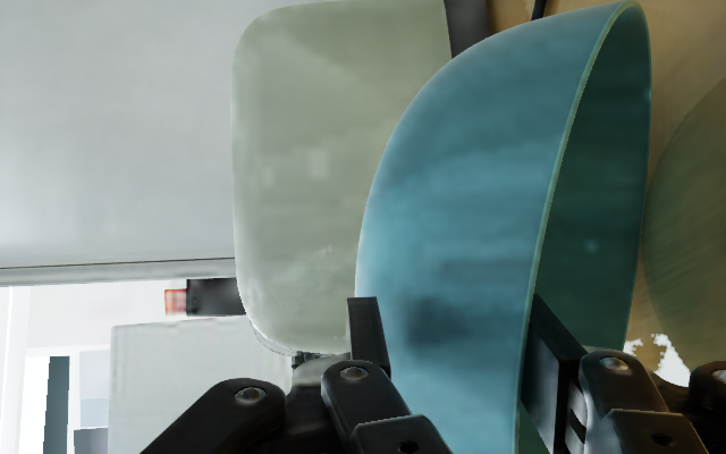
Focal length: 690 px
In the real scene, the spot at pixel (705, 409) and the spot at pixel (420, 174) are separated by 0.08 meters, point to point.
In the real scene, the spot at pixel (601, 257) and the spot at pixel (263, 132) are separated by 0.24 meters, point to point.
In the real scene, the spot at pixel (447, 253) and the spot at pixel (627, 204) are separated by 0.16 meters, point to point.
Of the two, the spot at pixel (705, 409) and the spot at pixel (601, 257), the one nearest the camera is the spot at pixel (705, 409).
